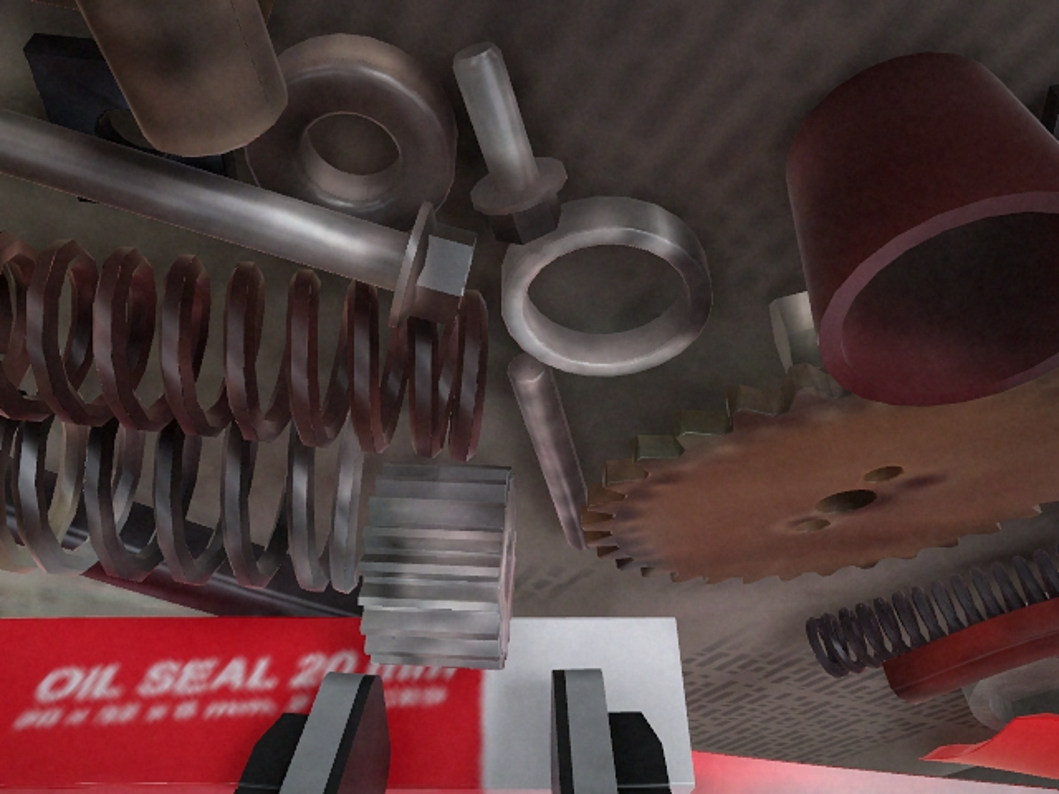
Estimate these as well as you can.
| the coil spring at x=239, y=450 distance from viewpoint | 95 millimetres |
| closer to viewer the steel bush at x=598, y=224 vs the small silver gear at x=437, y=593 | the steel bush |
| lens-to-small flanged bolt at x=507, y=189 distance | 75 millimetres |
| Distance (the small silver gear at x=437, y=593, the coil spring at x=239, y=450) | 29 millimetres |
